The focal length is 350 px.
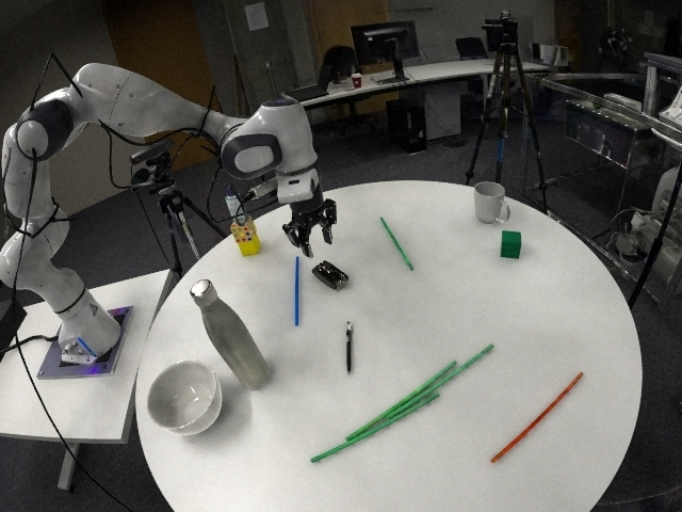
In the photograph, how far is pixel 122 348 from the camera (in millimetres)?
782

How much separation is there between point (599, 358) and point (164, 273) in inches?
46.69

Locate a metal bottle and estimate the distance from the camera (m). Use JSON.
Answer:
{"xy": [226, 338], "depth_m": 0.547}

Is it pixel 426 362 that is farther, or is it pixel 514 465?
pixel 426 362

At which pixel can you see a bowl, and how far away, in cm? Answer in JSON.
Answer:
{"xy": [194, 386], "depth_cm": 63.9}

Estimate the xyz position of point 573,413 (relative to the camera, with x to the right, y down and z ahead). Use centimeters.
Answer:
(40.6, 27.4, 47.3)

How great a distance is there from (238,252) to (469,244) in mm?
670

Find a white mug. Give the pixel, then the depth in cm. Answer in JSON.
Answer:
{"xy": [484, 207], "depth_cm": 89.6}

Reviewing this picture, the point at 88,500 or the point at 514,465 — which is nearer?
the point at 514,465

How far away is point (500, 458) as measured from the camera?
1.488ft

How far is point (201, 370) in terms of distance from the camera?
62.6cm

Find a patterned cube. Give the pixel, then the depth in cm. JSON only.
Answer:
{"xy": [246, 237], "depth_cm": 96.6}

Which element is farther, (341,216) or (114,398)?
(341,216)

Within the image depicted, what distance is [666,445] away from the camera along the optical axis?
0.82m

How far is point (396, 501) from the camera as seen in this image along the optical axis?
0.44 m

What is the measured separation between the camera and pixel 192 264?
2.36 m

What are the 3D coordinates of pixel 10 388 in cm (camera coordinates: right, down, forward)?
(-104.2, 41.8, 69.2)

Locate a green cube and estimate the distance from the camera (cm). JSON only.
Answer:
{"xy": [508, 244], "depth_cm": 78.8}

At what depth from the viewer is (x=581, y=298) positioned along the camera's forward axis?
2.172ft

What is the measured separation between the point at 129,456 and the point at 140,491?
200mm

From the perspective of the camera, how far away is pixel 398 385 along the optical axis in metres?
0.60

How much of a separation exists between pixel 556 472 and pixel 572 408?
125 mm
